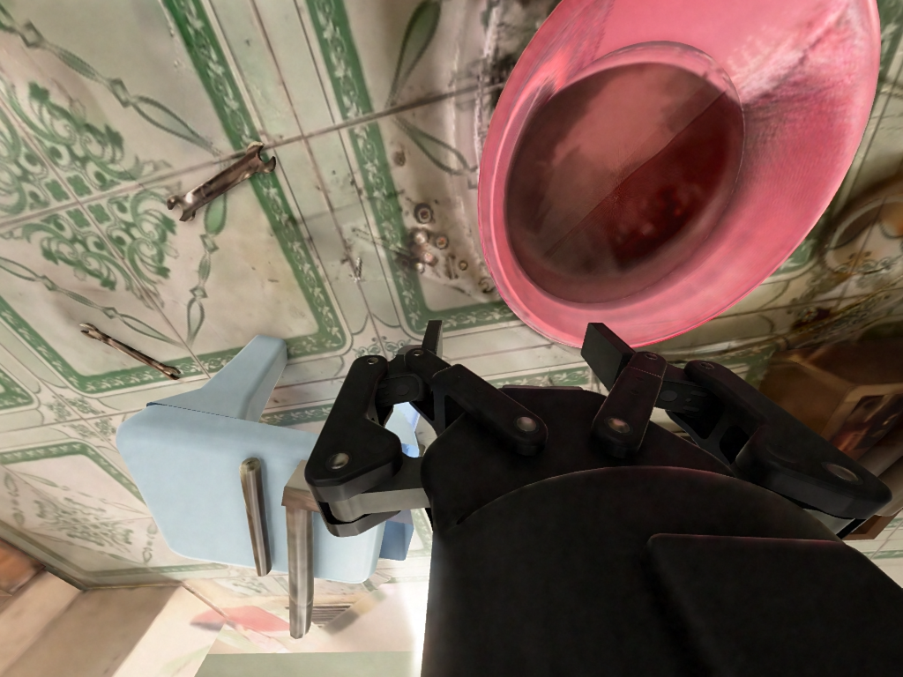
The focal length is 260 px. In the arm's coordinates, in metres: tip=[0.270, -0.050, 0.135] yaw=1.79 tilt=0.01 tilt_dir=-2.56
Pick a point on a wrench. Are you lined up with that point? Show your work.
Wrench: at (218, 186)
Going straight down, the gripper lands at: (487, 268)
Error right in the image ≈ -0.302 m
Error up in the image ≈ 0.089 m
Image right, in the arm's axes = (cos(yaw), sin(yaw)) = (cos(1.79), sin(1.79)) = (-0.217, 0.976)
Image up, in the arm's axes = (-sin(yaw), cos(yaw)) = (-0.976, -0.217)
Move = error right × image right + error up × image up = -0.302 × (-0.217, 0.976) + 0.089 × (-0.976, -0.217) = (-0.021, -0.314) m
Goal = tip + move = (0.270, -0.050) + (-0.021, -0.314) = (0.249, -0.364) m
Distance to move = √((-0.021)² + (-0.314)²) = 0.315 m
Lined up (within 0.02 m)? 0.315 ≥ 0.02, so no
